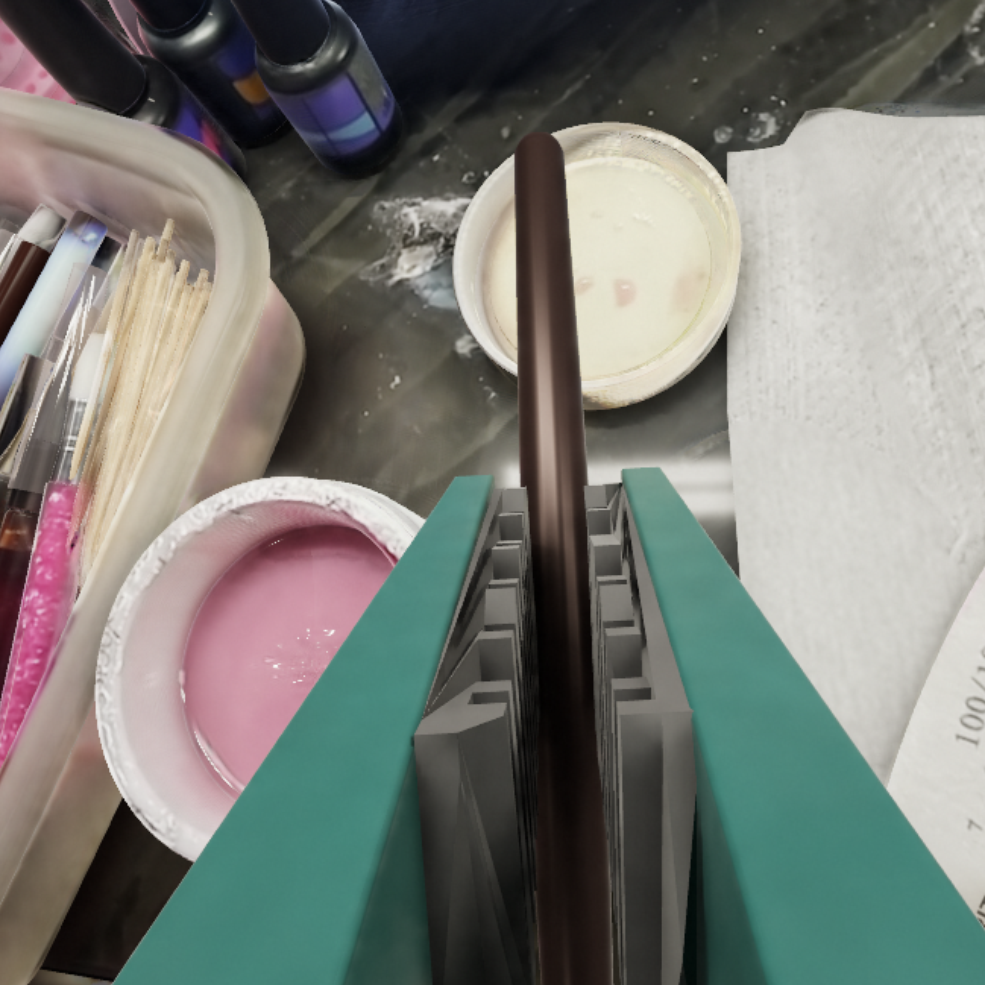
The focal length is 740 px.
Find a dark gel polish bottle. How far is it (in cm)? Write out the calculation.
Position in the image: (328, 100)
Opposite edges: (289, 121), (376, 62)
Size in pixels = √((376 - 289)² + (121 - 62)²) = 105 px
True size ≈ 2.5 cm
Distance from the camera = focal length · true size / size in pixels = 740 · 2.5 / 105 = 17.6 cm
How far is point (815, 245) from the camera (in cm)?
16.1
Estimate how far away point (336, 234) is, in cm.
18.9
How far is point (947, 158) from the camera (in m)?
0.16
